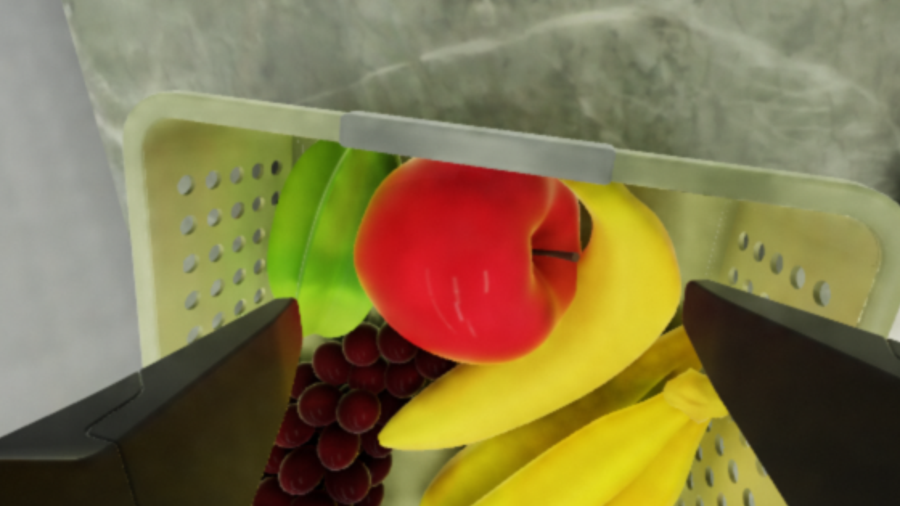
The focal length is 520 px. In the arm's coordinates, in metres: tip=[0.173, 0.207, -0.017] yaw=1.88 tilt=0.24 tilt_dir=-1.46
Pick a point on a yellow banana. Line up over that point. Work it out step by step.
Yellow banana: at (587, 354)
Where the gripper would land: (514, 241)
Offset right in the picture ≈ 0.023 m
Offset up in the picture ≈ -0.052 m
Picture right, in the arm's axes = (cos(yaw), sin(yaw)) = (cos(1.88), sin(1.88)) = (-0.304, 0.953)
Picture up, in the arm's axes = (-sin(yaw), cos(yaw)) = (-0.953, -0.304)
Move = offset right * picture right + offset up * picture up = 0.023 * (-0.304, 0.953) + (-0.052) * (-0.953, -0.304) = (0.043, 0.038) m
Goal = tip + move = (0.173, 0.207) + (0.043, 0.038) = (0.216, 0.245) m
Length of the move = sqrt(0.043^2 + 0.038^2) = 0.057 m
Lined up to begin with (within 0.02 m)? 0.057 >= 0.02, so no
